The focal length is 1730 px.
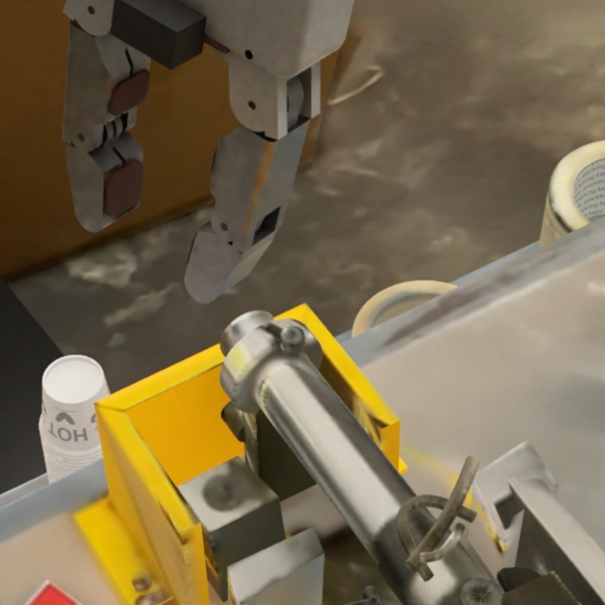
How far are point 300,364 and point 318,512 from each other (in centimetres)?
12.9

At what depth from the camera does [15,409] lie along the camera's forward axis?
1.66 meters

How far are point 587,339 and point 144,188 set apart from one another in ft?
4.30

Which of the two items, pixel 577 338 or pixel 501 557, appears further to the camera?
pixel 577 338

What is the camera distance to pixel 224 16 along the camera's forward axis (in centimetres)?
83.9

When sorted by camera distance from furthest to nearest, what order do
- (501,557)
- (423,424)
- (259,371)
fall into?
(423,424) → (501,557) → (259,371)

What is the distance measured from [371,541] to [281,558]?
0.07 metres

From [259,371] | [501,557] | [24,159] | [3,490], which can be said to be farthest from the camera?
[24,159]

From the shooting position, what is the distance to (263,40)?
83.1 centimetres

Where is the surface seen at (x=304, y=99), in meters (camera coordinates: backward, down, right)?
(-0.873, -0.103, 0.001)

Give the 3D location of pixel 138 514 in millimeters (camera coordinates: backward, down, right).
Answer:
(-834, 102, -79)

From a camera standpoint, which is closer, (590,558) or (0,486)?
(590,558)

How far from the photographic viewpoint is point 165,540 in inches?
31.74

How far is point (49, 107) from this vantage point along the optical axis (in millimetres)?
2294

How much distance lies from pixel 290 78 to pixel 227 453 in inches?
7.64

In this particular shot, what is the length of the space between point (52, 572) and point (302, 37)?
288mm

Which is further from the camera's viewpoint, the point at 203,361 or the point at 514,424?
the point at 514,424

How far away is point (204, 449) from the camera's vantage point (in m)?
0.87

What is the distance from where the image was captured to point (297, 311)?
0.86m

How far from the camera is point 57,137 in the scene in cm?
225.8

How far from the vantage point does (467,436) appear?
0.91 metres

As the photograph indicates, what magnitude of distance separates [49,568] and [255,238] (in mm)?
206

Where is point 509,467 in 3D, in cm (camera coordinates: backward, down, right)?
(-82.2, 7.8, 9.9)
